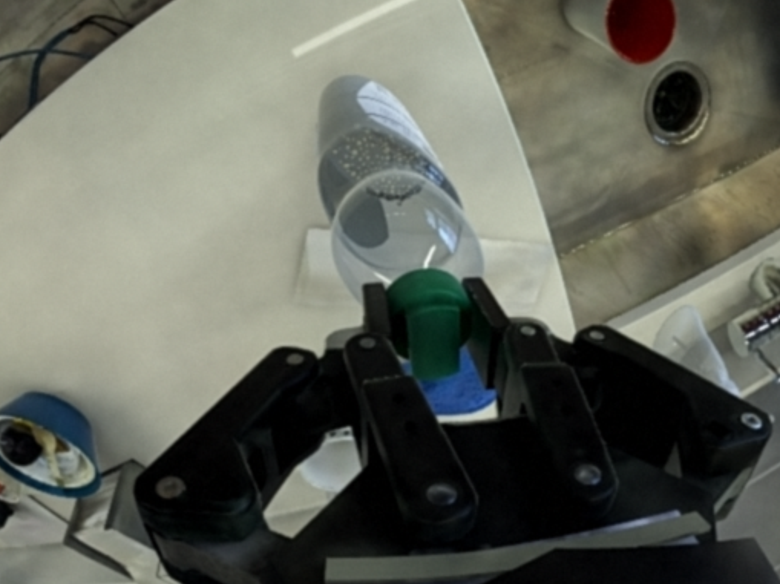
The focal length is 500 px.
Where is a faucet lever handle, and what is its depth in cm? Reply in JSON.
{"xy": [743, 328], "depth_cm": 41.9}
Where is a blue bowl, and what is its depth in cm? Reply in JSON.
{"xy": [57, 410], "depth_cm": 53.3}
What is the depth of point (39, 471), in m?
0.581
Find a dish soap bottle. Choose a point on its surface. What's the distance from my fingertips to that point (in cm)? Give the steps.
Where the fingertips would meet: at (421, 306), depth ≈ 17.1 cm
Dish soap bottle: at (394, 223), depth ≈ 16.6 cm
Forward = object depth - fingertip depth = 16.6 - 17.1 = -0.5 cm
Right of the fingertips ≈ -1.0 cm
Down from the fingertips ≈ -2.8 cm
Straight-line distance = √(forward² + right² + down²) = √((-0.5)² + (-1.0)² + (-2.8)²) = 3.0 cm
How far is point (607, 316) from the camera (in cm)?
52.6
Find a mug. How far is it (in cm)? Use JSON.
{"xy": [627, 6], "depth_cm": 43.3}
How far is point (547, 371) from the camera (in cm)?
9.8
